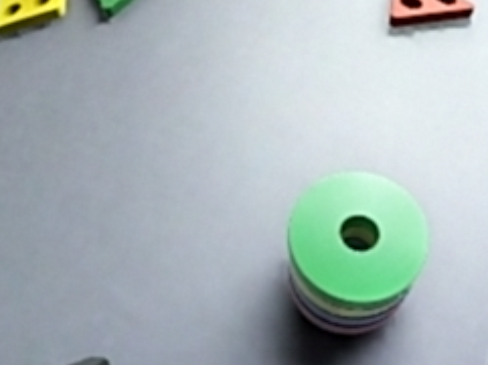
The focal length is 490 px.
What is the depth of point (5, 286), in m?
0.180
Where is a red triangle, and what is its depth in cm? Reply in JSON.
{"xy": [428, 1], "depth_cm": 23.9}
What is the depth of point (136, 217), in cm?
19.3
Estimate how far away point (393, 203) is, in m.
0.155
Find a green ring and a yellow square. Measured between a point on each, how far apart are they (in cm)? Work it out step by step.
Green ring: at (345, 268), depth ≈ 14.5 cm
Yellow square: at (17, 1), depth ≈ 25.5 cm
Gap across the image ≈ 22.6 cm
Depth gap = 25.5 − 14.5 = 11.0 cm
Total distance = √(gap across the image² + depth gap²) = √(22.6² + 11.0²) = 25.1 cm
